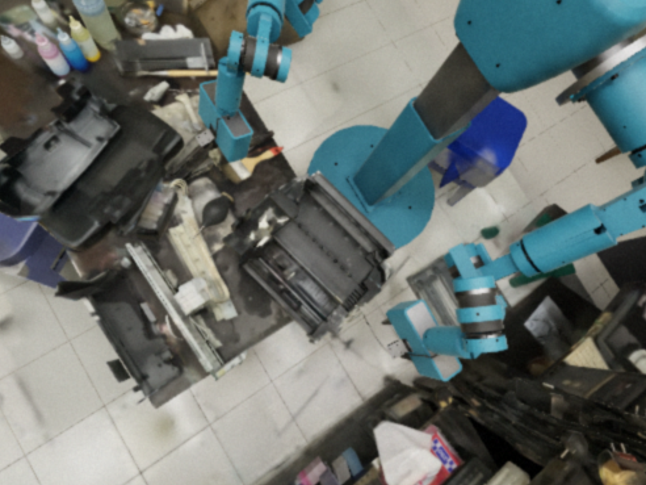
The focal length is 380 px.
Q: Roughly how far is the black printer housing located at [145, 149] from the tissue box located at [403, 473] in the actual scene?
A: about 102.0 centimetres
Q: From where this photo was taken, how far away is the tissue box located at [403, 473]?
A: about 94.4 centimetres
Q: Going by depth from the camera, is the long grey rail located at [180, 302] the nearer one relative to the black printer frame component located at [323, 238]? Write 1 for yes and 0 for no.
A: 1
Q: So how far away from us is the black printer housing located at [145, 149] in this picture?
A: about 89.8 centimetres
